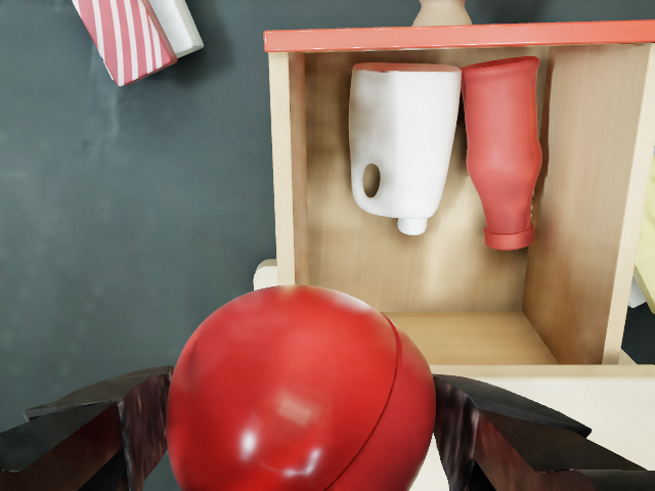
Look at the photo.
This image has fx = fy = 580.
Prompt: Estimate, in the real 3D scene, the distance from the striped block at <136, 45> to the white toy detergent jug at <404, 126>. Reply in plain English.
Response: They're about 10.6 cm apart.

Prompt: Next, the distance between the spot at <60, 337> and the red toy at <508, 121>. Reply in plain English.
Response: They're about 23.8 cm apart.

Prompt: What depth does the camera see the white toy detergent jug at <404, 126> at? Reply in plain English.
Response: It's 21.9 cm away.

Prompt: Determine whether the striped block at <136, 45> or the spot at <60, 337> is closer to the camera. Reply in plain English.
Response: The striped block at <136, 45>.

